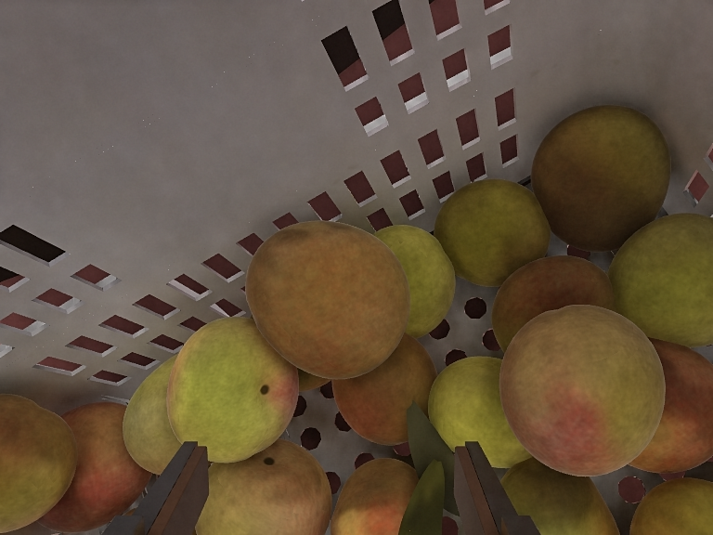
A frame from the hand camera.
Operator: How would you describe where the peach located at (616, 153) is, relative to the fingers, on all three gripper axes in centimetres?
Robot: 11.2 cm right, then 8.8 cm up, then 9.5 cm forward
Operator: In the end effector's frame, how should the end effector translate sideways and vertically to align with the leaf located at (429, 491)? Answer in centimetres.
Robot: 3.6 cm right, then 4.3 cm down
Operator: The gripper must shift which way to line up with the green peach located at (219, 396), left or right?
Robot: left
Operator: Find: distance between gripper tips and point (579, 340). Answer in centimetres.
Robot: 8.9 cm
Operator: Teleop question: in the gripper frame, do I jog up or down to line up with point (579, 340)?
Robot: up
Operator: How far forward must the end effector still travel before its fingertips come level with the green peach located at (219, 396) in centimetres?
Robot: 5.5 cm
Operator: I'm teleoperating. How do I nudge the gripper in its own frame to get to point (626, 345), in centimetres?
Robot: 9.3 cm right, then 2.8 cm up, then 2.9 cm forward
